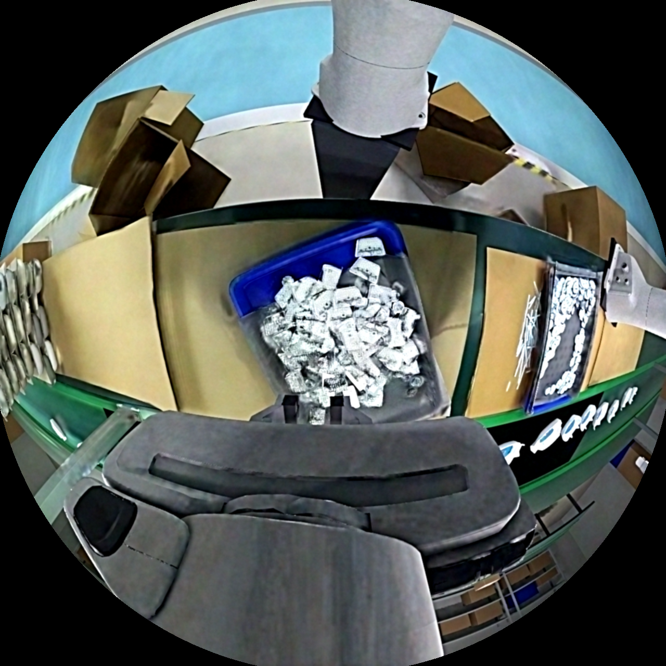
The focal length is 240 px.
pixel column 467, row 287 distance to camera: 325 millimeters.
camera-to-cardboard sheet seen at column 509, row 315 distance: 337 millimeters.
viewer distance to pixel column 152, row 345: 310 millimeters.
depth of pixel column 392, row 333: 310 millimeters.
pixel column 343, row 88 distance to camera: 172 millimeters.
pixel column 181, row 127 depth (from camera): 648 millimeters.
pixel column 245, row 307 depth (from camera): 319 millimeters.
